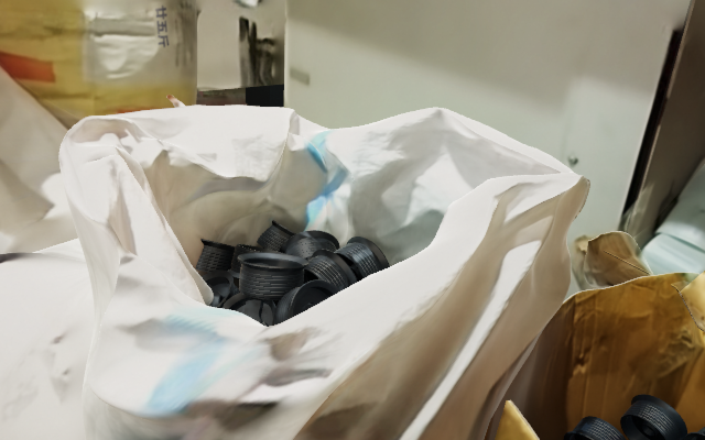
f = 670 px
[INFO] the black cap near (275, 270) distance from viewpoint (centimetres): 67.1
[INFO] depth at point (613, 377) (centimetres): 87.3
[INFO] sensor-to-point (40, 163) distance (centimetres): 128.8
[INFO] lens-to-point (631, 169) distance (centimetres): 89.5
[INFO] range offset point (191, 125) behind point (537, 266) (centimetres): 13.6
